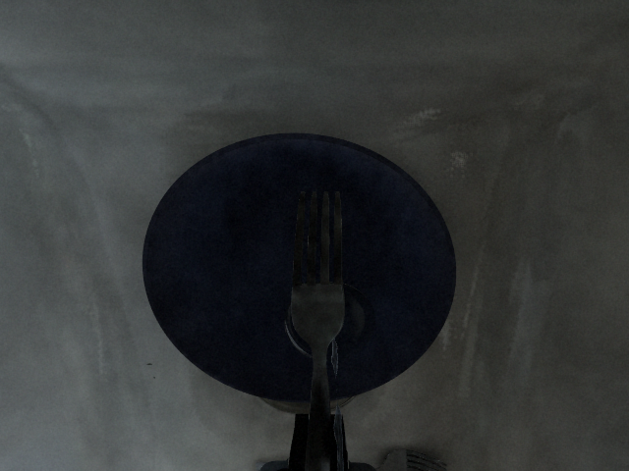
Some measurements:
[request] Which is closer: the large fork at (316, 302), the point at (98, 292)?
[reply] the large fork at (316, 302)
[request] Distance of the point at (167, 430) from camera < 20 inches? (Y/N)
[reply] Y
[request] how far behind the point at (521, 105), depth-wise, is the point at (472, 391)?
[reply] 3.0 inches
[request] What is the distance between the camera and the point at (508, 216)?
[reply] 8.0 inches
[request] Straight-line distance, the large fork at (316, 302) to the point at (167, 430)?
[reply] 9.8 inches
